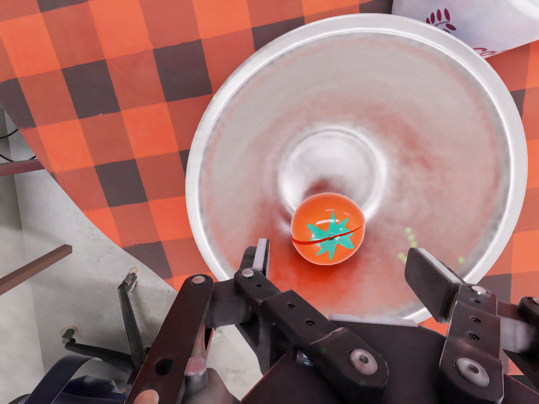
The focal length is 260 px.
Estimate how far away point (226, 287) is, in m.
0.110
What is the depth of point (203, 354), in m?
0.094
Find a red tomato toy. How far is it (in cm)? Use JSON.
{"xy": [318, 224], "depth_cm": 19.2}
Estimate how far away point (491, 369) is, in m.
0.063
